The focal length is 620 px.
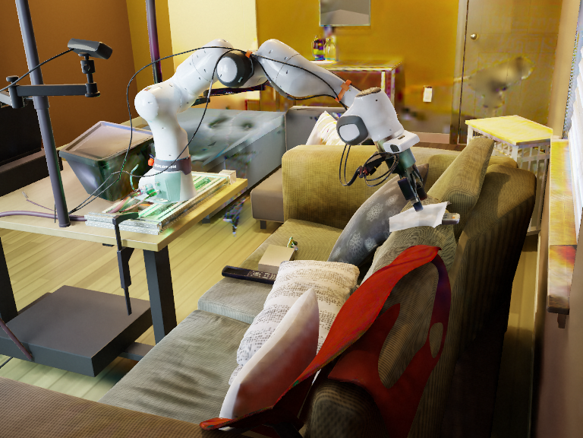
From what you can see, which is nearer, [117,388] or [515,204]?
[117,388]

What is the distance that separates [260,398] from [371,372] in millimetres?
274

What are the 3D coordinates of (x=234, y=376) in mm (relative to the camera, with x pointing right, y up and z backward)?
(-156, -427, -1690)

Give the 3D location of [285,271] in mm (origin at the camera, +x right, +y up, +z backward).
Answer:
(-21, -170, -2030)

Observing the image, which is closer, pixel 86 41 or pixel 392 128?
pixel 86 41

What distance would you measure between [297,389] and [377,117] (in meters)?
0.799

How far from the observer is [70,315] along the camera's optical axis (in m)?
2.591

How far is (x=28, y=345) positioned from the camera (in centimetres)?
241.2

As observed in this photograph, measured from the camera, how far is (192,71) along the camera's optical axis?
6.195 feet

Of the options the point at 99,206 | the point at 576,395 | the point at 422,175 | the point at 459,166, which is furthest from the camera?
the point at 422,175

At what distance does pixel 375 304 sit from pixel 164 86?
3.749 ft

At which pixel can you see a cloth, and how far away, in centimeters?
(364, 331), 107.0 centimeters

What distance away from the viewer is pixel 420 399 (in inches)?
44.80

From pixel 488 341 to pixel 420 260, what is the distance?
0.925m

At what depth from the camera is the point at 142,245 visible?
74.47 inches

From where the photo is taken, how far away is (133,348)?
2.512 meters

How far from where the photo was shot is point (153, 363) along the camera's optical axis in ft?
5.914

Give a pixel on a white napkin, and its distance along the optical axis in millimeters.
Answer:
(430, 213), 1704 millimeters

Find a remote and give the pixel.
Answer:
(239, 271)

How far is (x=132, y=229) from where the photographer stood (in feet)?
6.402
